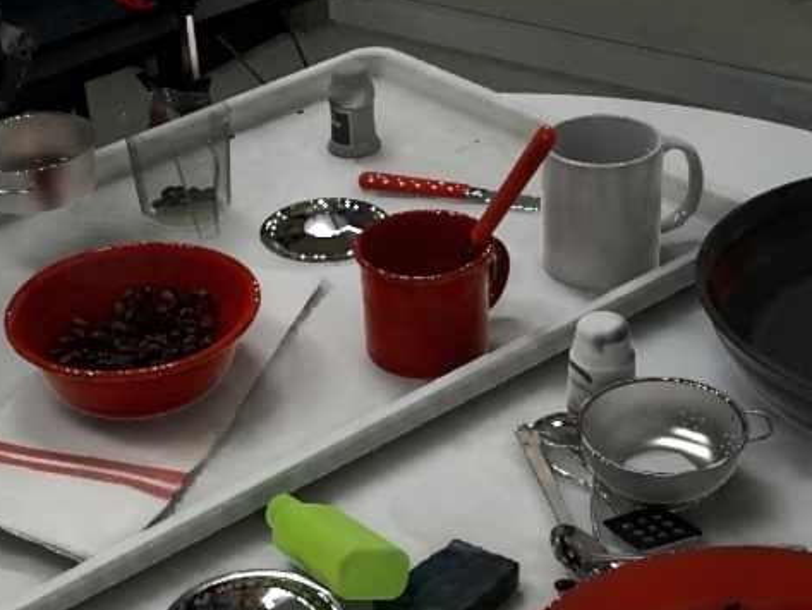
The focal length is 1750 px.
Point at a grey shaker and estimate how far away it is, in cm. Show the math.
Pixel: (354, 124)
Edges: (353, 60), (353, 159)
Size in pixels = 159 − 60 = 99 px
Actual size ≈ 7.8 cm
Distance = focal length × actual size / size in pixels = 1750 × 7.8 / 99 = 137.9 cm
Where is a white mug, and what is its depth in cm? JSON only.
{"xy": [617, 200], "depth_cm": 115.3}
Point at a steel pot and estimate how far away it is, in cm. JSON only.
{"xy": [28, 164], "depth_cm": 128.9}
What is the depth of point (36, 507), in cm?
100.8
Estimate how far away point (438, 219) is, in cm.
114.2
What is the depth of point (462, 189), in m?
1.32
